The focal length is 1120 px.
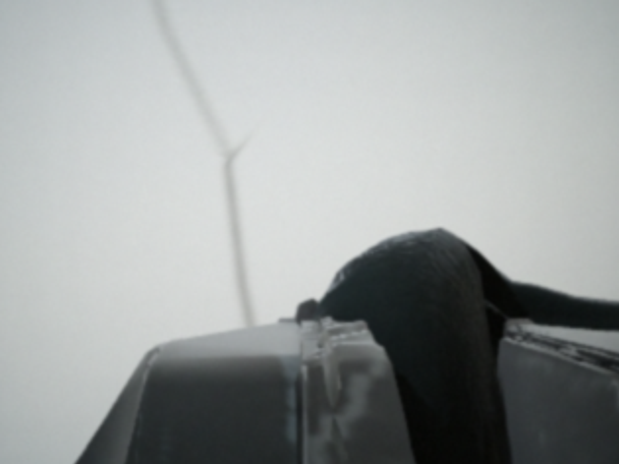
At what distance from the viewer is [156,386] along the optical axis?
4.4 centimetres

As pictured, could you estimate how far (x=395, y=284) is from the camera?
0.072 m

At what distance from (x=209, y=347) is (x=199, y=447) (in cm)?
1.3

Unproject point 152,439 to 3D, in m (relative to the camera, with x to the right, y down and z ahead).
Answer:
(-0.006, 0.008, 0.041)

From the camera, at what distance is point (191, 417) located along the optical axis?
0.042 metres

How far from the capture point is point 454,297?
76mm

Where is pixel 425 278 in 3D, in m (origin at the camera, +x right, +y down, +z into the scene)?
(0.008, 0.003, 0.074)

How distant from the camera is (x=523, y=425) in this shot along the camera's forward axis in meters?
0.067

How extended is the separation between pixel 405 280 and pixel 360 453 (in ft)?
0.110

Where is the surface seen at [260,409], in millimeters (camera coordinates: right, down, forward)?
(-2, 7, 43)

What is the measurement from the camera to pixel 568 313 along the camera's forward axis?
3.67 inches

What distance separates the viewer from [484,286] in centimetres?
9.0

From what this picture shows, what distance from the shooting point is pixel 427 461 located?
6.6 cm

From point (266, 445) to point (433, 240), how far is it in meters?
0.042

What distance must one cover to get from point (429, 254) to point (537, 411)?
1.8cm

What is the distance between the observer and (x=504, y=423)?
7.4cm
